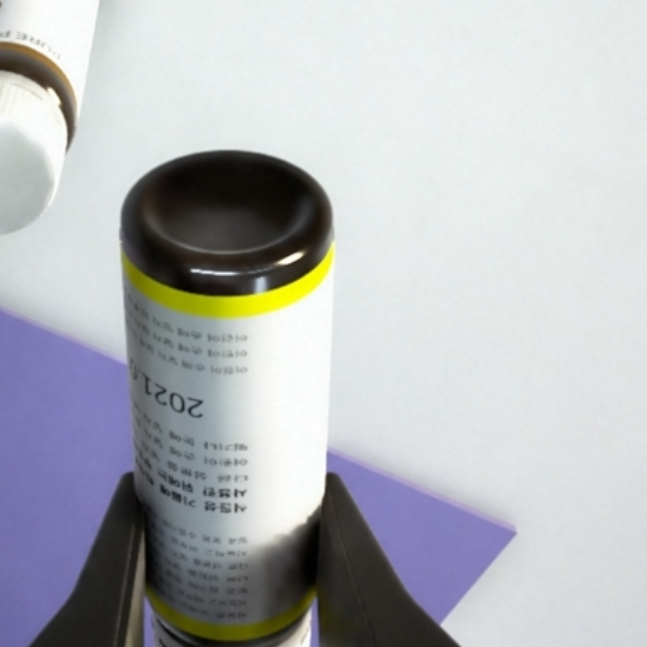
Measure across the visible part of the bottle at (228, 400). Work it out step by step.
Real size ≈ 2.3 cm
Edge pixels: (130, 400), (328, 400)
Apparent size = 328 − 130 = 198 px
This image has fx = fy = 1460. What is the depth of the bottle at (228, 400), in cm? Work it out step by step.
Depth = focal length × real size / apparent size = 1460 × 2.3 / 198 = 17.0 cm
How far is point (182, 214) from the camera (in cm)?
16.0
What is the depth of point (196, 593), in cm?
17.9
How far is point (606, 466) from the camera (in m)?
0.340
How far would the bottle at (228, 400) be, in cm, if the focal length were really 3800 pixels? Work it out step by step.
Depth = focal length × real size / apparent size = 3800 × 2.3 / 198 = 44.1 cm
